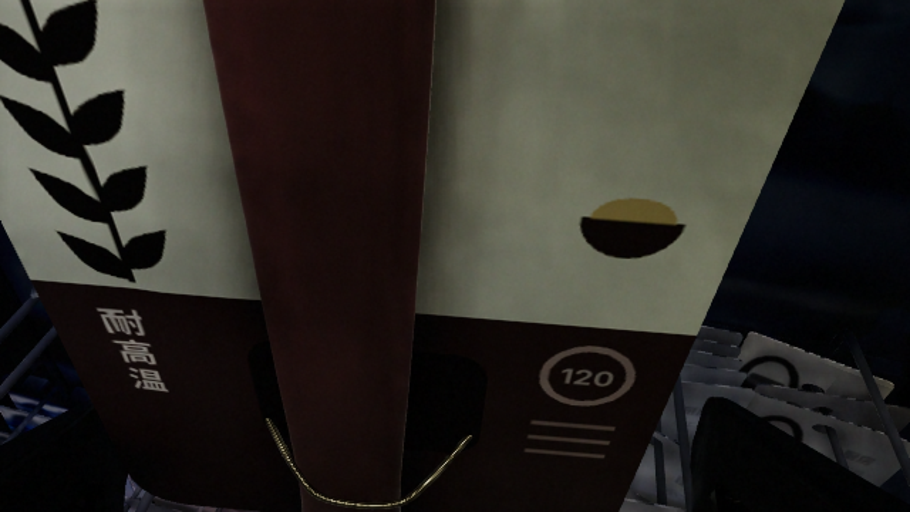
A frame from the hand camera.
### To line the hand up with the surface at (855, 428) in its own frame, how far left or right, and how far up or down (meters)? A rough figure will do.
0.25 meters right; 0.20 meters down.

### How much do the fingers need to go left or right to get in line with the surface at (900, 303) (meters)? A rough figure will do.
0.31 meters right.

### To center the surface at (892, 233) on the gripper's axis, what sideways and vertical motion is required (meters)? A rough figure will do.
0.28 meters right; 0.10 meters down.

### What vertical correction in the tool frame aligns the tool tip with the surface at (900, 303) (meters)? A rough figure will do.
0.16 meters down.

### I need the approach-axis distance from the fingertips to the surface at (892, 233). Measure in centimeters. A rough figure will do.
26 centimeters.

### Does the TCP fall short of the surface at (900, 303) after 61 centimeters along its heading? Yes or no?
No.

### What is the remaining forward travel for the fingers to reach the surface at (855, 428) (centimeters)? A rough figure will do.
19 centimeters.

